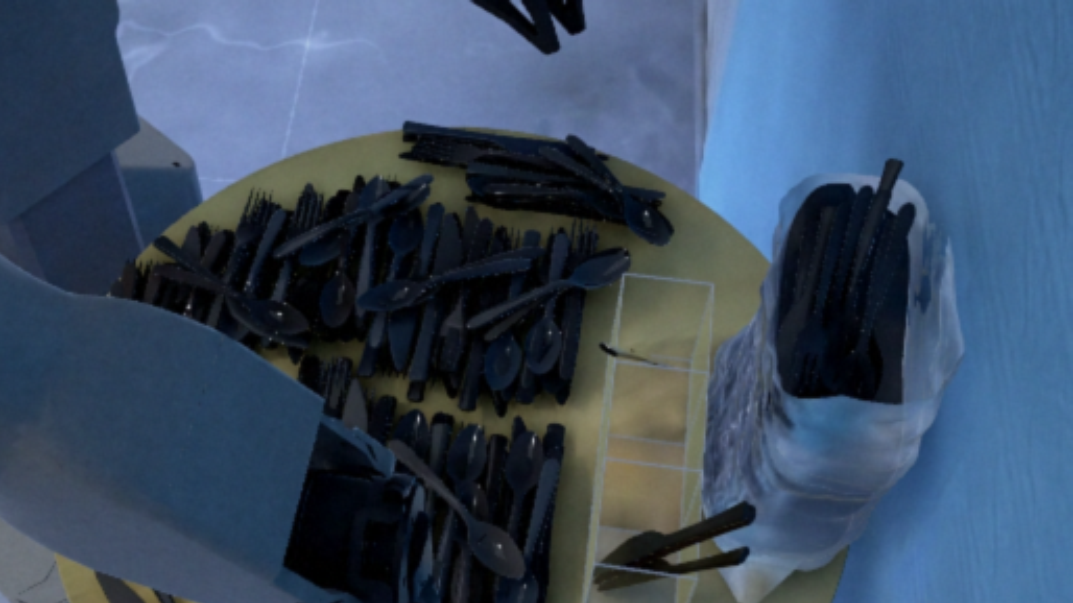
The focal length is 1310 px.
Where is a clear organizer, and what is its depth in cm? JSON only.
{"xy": [656, 414], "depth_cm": 92.7}
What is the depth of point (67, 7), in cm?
103.6
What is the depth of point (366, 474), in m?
0.614
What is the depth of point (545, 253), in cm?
104.4
